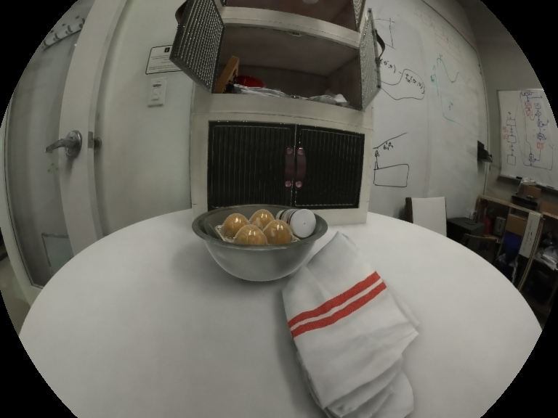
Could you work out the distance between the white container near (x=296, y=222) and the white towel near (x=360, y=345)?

19.4 centimeters

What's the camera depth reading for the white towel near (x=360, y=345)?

13.1 centimeters

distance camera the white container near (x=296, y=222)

29.5 centimeters

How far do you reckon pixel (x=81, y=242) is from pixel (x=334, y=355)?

87.2 centimeters

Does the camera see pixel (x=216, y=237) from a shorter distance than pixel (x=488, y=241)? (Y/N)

Y

